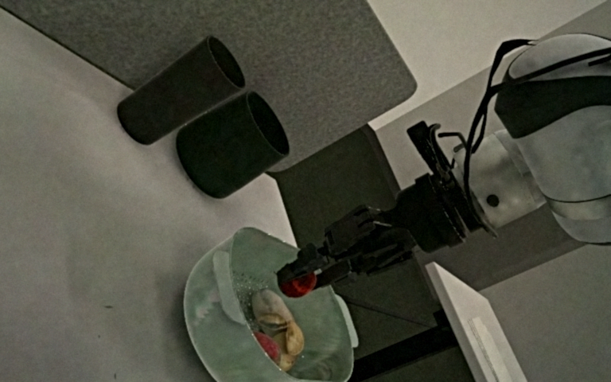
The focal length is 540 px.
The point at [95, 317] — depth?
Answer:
About 476 mm from the camera.
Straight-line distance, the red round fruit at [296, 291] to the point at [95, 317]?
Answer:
My estimate is 218 mm.
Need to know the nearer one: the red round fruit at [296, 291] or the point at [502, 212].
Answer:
Going with the point at [502, 212].
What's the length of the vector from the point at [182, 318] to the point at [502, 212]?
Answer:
It comes to 351 mm.
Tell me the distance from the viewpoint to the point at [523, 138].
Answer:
425 mm.
